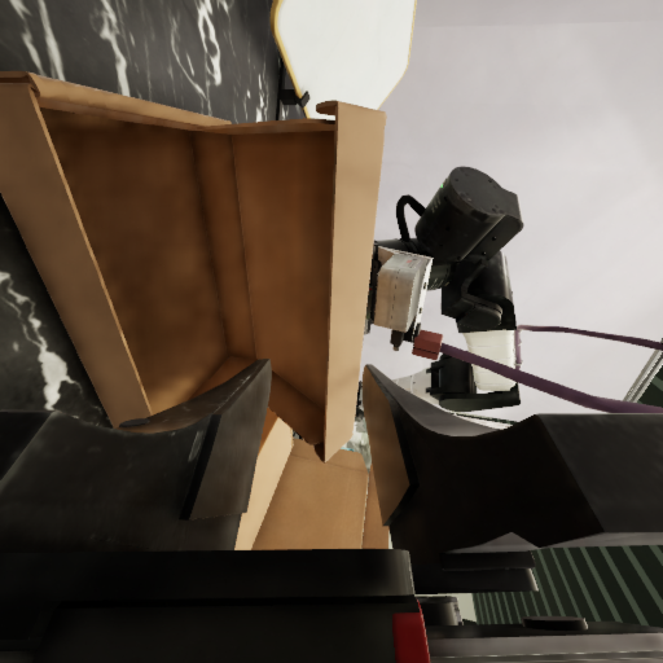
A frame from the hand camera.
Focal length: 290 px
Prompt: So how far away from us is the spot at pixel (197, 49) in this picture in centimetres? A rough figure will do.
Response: 21 cm

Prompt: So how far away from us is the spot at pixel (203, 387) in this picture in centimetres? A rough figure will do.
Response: 26 cm

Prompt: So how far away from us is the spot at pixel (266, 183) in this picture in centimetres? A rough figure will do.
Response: 20 cm

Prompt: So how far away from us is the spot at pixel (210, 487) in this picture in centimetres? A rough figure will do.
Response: 7 cm

